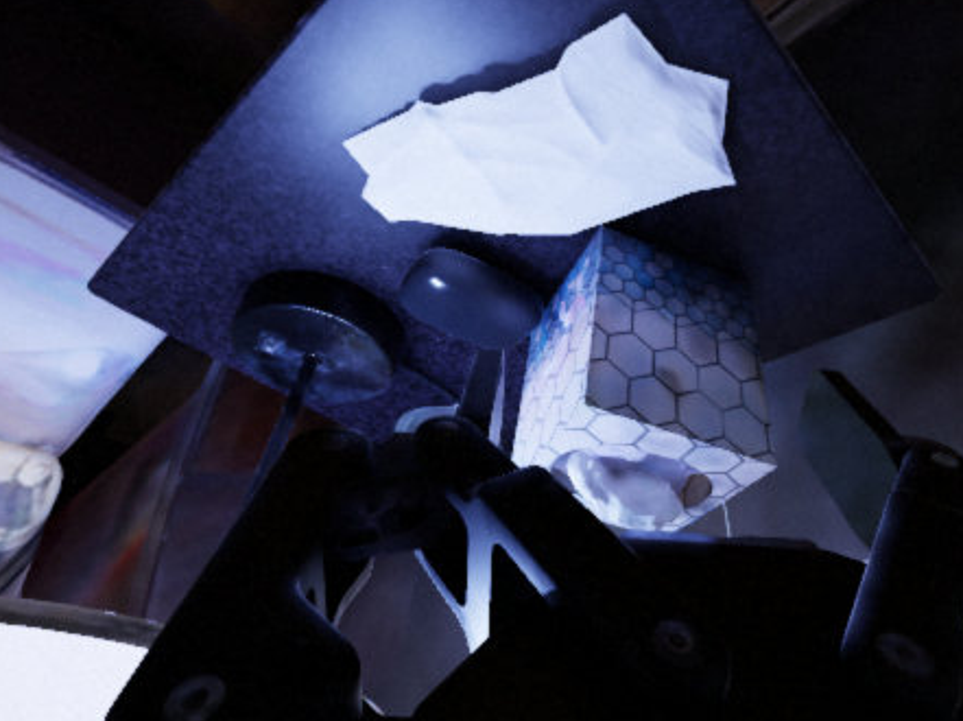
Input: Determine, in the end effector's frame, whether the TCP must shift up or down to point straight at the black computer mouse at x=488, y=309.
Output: Down
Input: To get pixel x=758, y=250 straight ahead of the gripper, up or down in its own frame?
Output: Down
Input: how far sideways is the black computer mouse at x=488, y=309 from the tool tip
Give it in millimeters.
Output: Left by 67 mm
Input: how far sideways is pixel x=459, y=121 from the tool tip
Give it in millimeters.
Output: Left by 73 mm
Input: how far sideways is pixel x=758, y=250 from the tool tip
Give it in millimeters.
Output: Right by 98 mm
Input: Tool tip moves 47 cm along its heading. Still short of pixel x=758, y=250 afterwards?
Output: No
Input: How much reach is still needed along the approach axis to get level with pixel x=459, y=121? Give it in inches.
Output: About 7.2 in
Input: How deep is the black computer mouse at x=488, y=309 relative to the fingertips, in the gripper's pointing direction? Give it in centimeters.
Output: About 22.3 cm
